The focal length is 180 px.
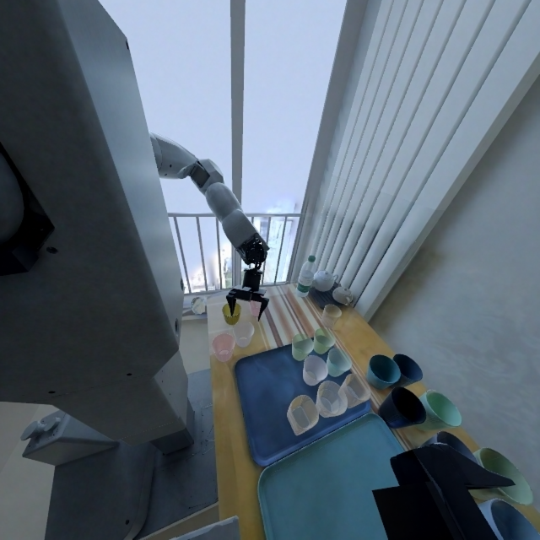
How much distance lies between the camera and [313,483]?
15.64 inches

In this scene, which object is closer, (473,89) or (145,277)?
(145,277)

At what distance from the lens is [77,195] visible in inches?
6.01

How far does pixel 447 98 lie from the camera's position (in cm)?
48.8

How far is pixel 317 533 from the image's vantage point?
346 mm

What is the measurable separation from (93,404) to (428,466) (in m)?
0.509

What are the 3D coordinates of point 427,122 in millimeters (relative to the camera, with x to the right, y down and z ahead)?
(480, -449, 537)

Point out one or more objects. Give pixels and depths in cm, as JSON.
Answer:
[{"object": "clear round glass", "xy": [326, 404], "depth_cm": 51.7}, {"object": "frosted white cup", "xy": [240, 330], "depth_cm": 65.4}, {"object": "black tumbler", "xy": [402, 408], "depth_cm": 50.4}, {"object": "clear square-based glass", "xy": [303, 416], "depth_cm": 48.6}, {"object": "teal tumbler", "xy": [382, 364], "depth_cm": 57.3}, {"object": "mint ribbed tumbler", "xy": [434, 401], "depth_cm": 50.2}]

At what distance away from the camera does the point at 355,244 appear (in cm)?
85.7

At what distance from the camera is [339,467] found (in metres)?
0.422

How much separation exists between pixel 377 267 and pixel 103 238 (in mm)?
854

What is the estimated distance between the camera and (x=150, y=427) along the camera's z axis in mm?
469

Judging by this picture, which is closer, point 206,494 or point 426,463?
point 426,463

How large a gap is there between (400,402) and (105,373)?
2.350 feet

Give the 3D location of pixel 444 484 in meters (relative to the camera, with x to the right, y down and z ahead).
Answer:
(0.112, 0.138, 0.113)

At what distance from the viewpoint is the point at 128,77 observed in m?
0.207

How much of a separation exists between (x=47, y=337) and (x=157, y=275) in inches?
5.93

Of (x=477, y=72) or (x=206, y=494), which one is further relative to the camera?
(x=206, y=494)
